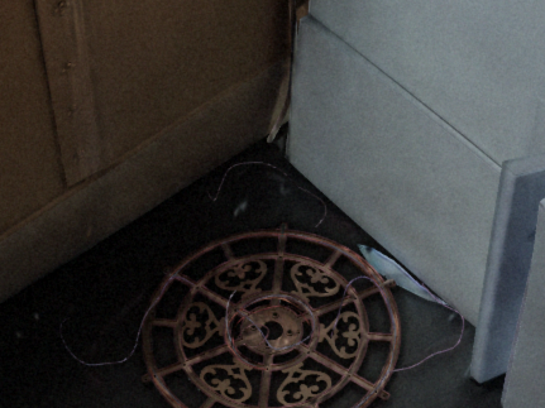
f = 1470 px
the surface at column 535, row 33/the surface at column 181, row 196 farther from lens ... The surface at column 181, row 196
Distance (the reddish lattice disc at column 290, row 342, the surface at column 111, row 283) ... 0.20 m
depth reading for the surface at column 186, row 89 ... 1.44 m
the reddish lattice disc at column 290, row 342 observed depth ... 1.50 m
the surface at column 343, row 310 ↔ the surface at column 535, row 33 distance ... 0.43 m
the surface at column 343, row 310 rearward offset from the surface at column 63, row 77 ... 0.24 m
